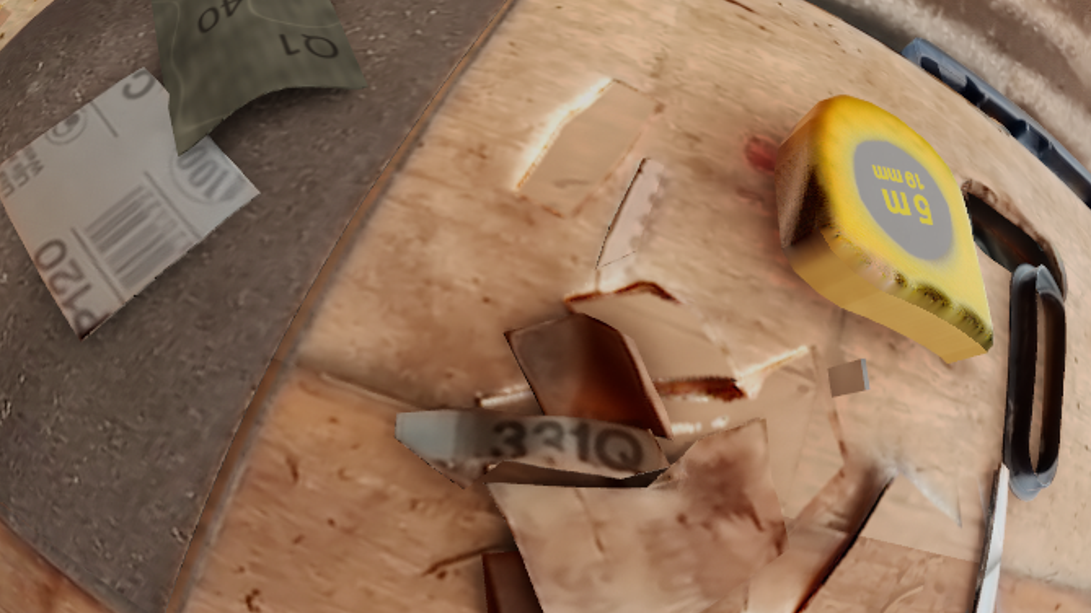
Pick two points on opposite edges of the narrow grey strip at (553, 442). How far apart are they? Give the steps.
Real span ~ 6.5 cm
Opposite edges: (411, 451), (653, 436)
Span in the image = sqrt((653 - 411)**2 + (451 - 436)**2) = 242 px
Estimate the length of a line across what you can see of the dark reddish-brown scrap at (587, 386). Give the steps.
Real span ~ 3.0 cm
Opposite edges: (540, 408), (642, 361)
Span in the image = sqrt((642 - 540)**2 + (408 - 361)**2) = 112 px
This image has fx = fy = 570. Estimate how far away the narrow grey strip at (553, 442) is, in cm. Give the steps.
Depth = focal length * real span / span in the image = 570 * 6.5 / 242 = 15.3 cm
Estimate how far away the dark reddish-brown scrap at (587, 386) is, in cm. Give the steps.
Depth = focal length * real span / span in the image = 570 * 3.0 / 112 = 15.3 cm
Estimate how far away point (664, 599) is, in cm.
14.4
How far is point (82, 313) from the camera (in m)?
0.140
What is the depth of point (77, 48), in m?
0.154
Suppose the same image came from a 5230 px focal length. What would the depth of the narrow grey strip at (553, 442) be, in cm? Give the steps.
Depth = focal length * real span / span in the image = 5230 * 6.5 / 242 = 140.5 cm
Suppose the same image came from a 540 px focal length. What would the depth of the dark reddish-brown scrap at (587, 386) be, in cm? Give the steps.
Depth = focal length * real span / span in the image = 540 * 3.0 / 112 = 14.5 cm
